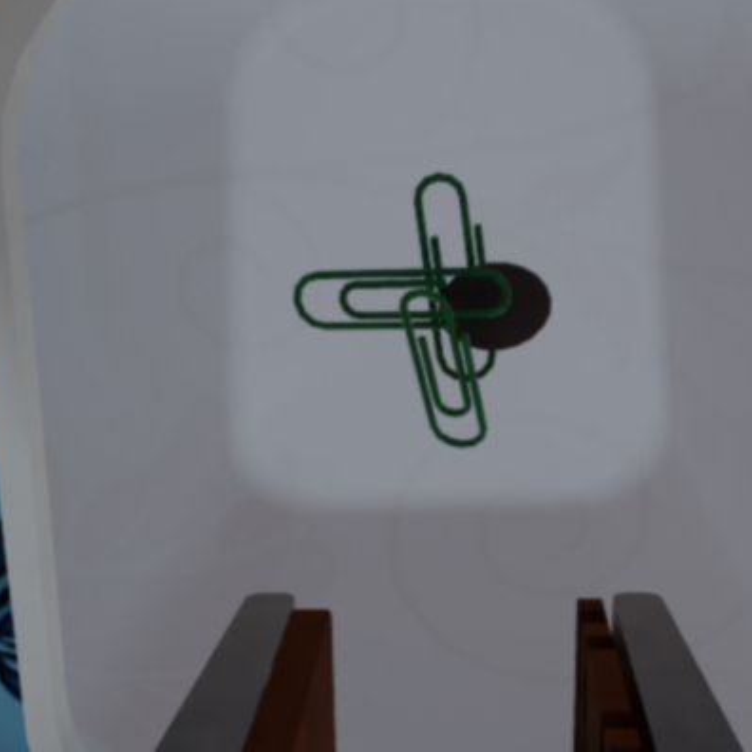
The side of the gripper that the spot at <4, 261> is on is the left.
Lining up the fingers on the green paper clip located at <411, 337> means moving them 1 centimeter left and 2 centimeters up.
In the pointing direction, the distance still to close between the jaws and the green paper clip located at <411, 337> is 5 centimeters.
The gripper-frame vertical offset from the gripper line to the spot at <4, 261> comes out to 3 centimeters up.
